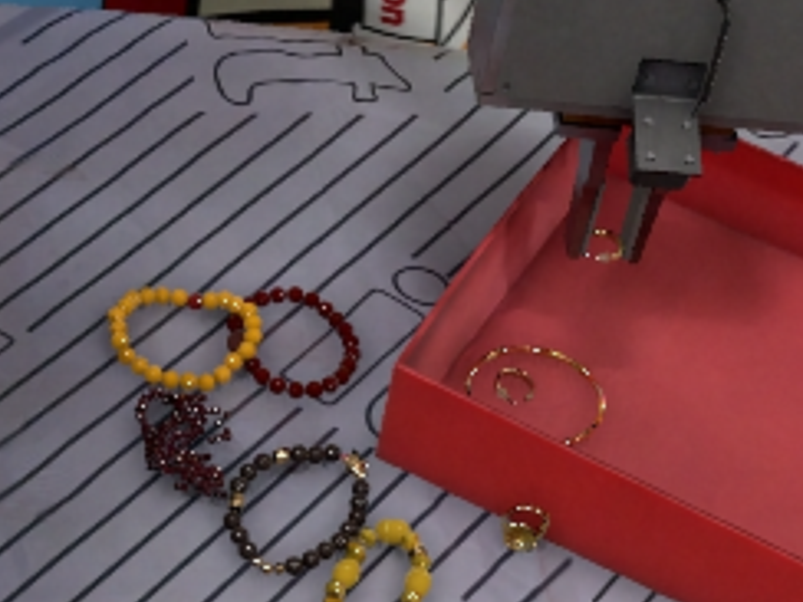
### The dark brown bead bracelet at (238, 485) — how wide is it in reality? I need it in cm. No need to be exact. Answer in JSON.
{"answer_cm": 5}

### If I drew a straight line from the dark red bead strand at (172, 468) to the yellow oval bead bracelet at (350, 564), how long would it be? I need it in cm. No need to be exact. Answer in JSON.
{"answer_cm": 8}

### I'd like the distance from the camera to the yellow oval bead bracelet at (350, 564). I need it in cm. No need to be exact. Answer in JSON.
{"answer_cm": 96}

### Give me the depth of the yellow bead bracelet at (169, 383). I need it in cm. No need to be exact. Answer in JSON.
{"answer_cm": 102}

### Compute the norm of the vector from the yellow bead bracelet at (169, 383) to the dark brown bead bracelet at (238, 485). I need it in cm. No need to be exact. Answer in JSON.
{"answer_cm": 7}

